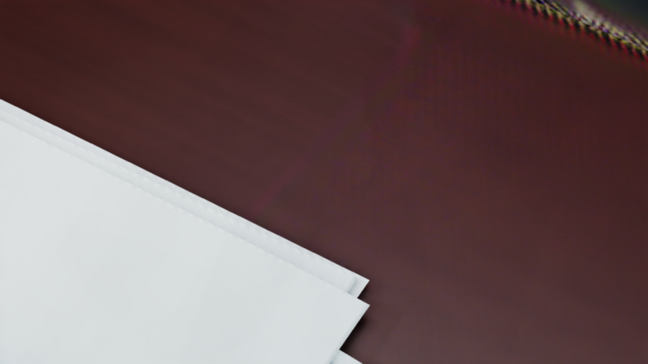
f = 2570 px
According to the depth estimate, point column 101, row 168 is 67.2 cm from the camera.
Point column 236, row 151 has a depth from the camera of 68.4 cm.
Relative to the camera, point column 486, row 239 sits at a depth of 67.0 cm.
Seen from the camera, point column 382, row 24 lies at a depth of 71.4 cm.
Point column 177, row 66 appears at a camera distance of 70.1 cm.
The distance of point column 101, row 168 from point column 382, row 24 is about 9.5 cm.
